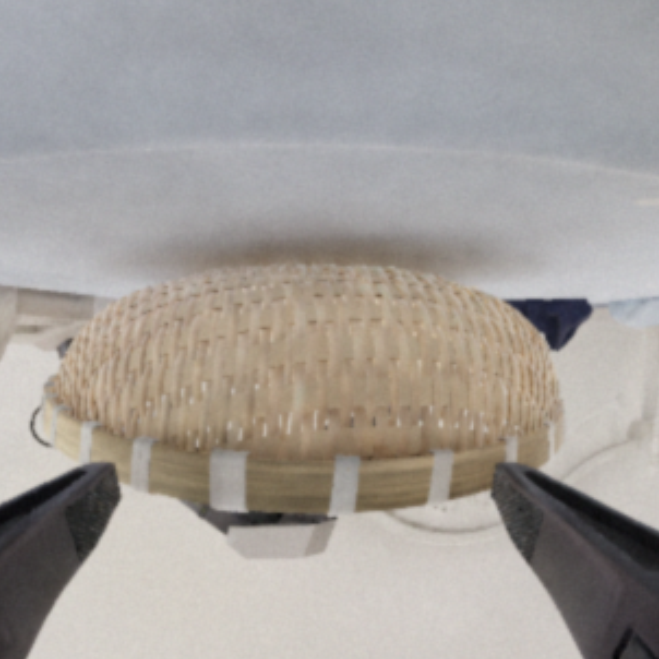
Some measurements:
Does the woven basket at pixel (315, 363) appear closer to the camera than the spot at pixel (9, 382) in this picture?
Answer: yep
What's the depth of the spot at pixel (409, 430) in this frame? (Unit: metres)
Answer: 0.117
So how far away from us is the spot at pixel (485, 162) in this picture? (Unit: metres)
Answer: 0.071
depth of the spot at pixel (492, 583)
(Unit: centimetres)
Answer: 126.9
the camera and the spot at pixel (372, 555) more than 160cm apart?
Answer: nope
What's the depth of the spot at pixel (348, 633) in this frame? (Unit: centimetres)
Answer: 125.0
